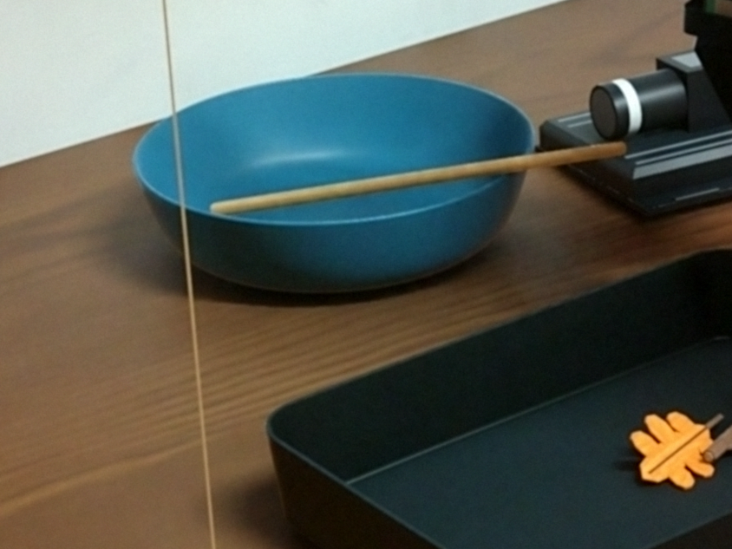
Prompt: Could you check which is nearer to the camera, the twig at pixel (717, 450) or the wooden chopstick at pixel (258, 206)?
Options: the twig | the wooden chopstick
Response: the twig

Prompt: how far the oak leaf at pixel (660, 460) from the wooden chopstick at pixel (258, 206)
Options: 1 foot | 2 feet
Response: 1 foot

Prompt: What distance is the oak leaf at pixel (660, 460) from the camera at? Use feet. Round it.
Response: 4 feet

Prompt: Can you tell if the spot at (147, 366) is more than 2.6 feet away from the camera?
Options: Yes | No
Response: Yes

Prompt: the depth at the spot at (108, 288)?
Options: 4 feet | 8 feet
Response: 4 feet

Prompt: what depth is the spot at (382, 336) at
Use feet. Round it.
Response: 4 feet

